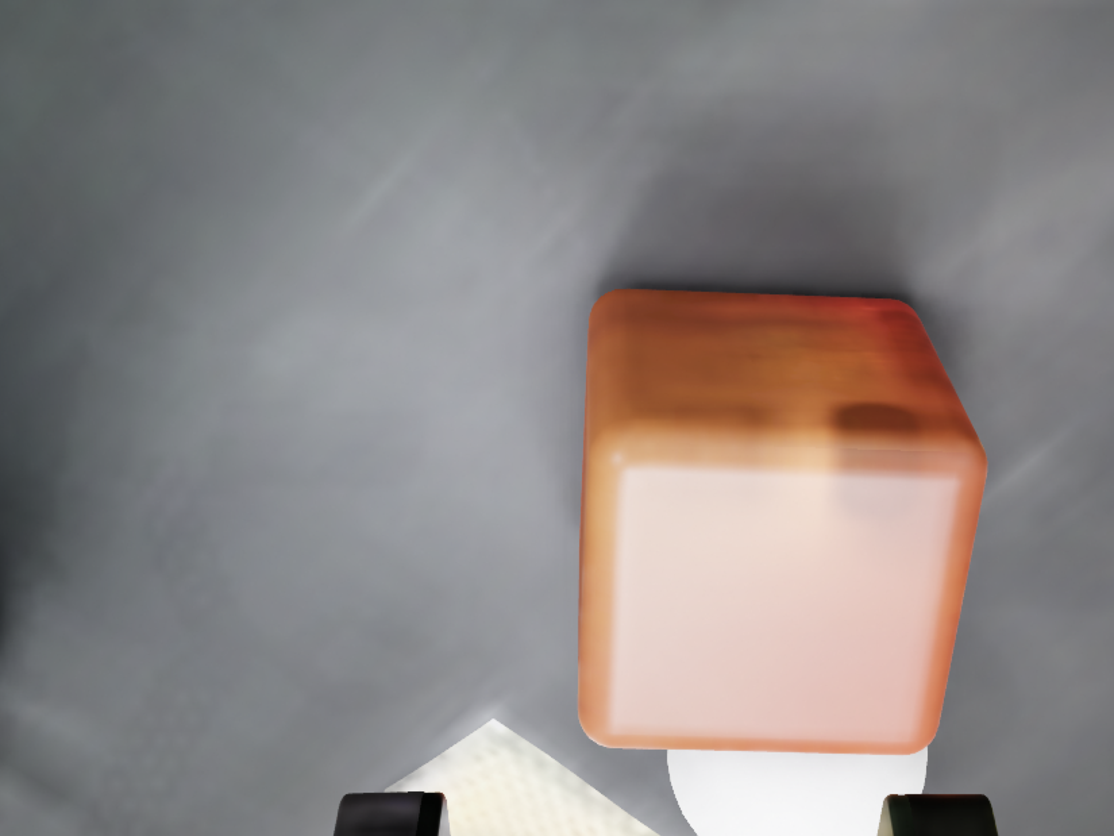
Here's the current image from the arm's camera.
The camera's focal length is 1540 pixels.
From this photo, how wide is the orange-red block? Measure in centimeters. Round it.
Answer:
5 cm
